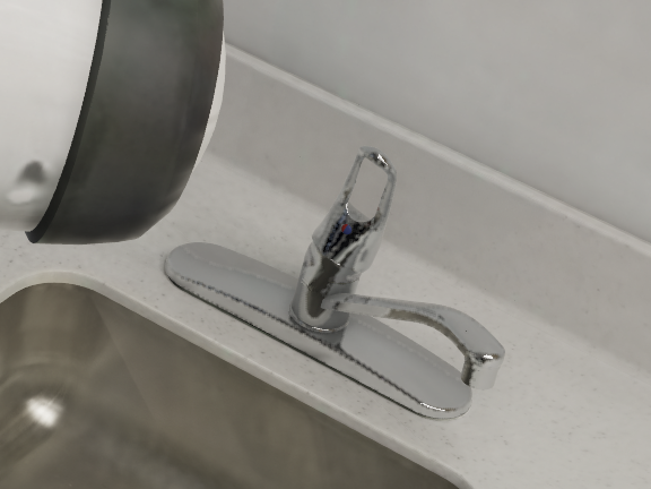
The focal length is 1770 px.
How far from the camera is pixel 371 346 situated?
1.280 metres

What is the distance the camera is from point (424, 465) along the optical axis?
4.023 feet

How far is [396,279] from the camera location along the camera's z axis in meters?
1.387

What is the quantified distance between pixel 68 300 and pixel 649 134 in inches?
17.66

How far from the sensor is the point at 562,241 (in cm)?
133.6

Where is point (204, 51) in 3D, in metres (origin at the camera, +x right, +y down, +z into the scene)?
(-0.034, -0.055, 0.502)

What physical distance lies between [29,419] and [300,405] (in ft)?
0.775

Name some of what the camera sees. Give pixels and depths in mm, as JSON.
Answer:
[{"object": "faucet handle", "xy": [349, 245], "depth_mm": 1241}, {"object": "faucet spout", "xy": [488, 361], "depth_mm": 1084}, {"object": "faucet base plate", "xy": [431, 389], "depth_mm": 1263}]

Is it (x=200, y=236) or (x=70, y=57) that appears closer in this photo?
(x=70, y=57)

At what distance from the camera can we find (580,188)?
52.18 inches

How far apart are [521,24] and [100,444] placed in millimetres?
454

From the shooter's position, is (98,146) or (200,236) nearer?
(98,146)

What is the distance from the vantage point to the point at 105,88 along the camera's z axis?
48.5 cm

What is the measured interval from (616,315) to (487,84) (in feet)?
0.655

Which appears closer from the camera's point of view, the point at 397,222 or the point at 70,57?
the point at 70,57

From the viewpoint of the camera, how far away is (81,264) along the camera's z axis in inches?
51.86

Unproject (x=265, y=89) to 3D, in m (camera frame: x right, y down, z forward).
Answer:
(-0.048, -0.123, 1.414)

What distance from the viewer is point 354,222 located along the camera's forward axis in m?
1.235
